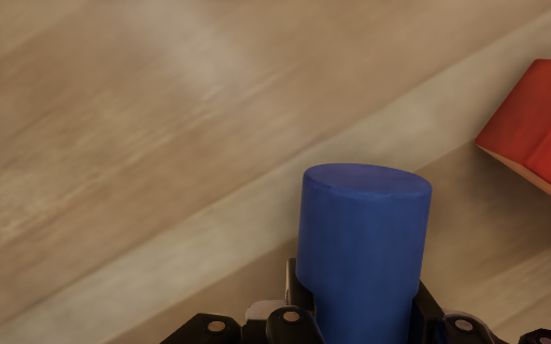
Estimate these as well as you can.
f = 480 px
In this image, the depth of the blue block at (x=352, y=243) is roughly 129 millimetres.
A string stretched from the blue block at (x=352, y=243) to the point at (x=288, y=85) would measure 61 millimetres.
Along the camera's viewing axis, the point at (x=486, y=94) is 165 millimetres out.
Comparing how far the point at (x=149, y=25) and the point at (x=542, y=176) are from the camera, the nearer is the point at (x=542, y=176).
